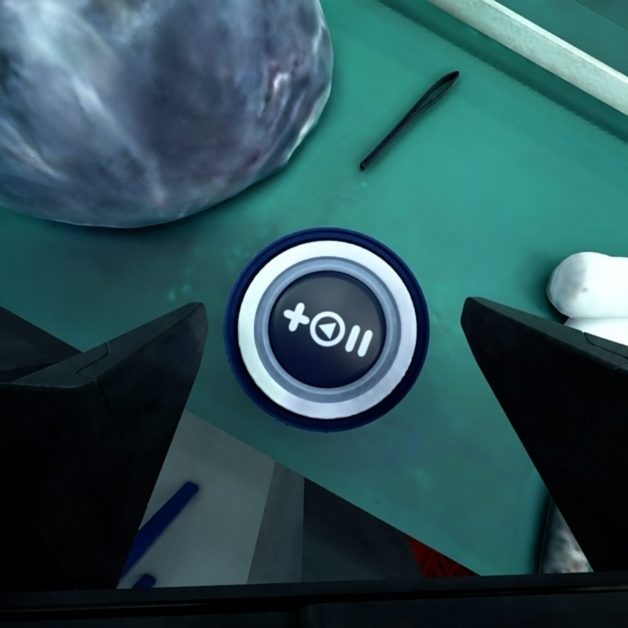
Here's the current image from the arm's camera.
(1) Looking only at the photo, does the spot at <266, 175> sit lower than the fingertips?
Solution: No.
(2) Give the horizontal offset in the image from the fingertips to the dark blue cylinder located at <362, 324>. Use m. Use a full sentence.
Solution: Laterally, the dark blue cylinder located at <362, 324> lies away from the gripper tips by 0.012 m to the right.
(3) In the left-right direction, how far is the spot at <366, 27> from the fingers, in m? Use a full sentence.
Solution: Lining my fingers up with the spot at <366, 27> takes a sideways move of 0.035 m to the right.
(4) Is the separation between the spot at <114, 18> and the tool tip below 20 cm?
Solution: Yes.
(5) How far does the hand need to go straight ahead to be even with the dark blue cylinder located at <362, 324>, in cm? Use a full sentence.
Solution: The remaining forward travel before the fingers are even with the dark blue cylinder located at <362, 324> is 1.6 cm.
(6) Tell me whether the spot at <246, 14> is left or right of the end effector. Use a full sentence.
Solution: To bring the tool in line with the spot at <246, 14>, nudge it left.
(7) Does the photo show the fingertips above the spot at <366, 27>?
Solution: No.
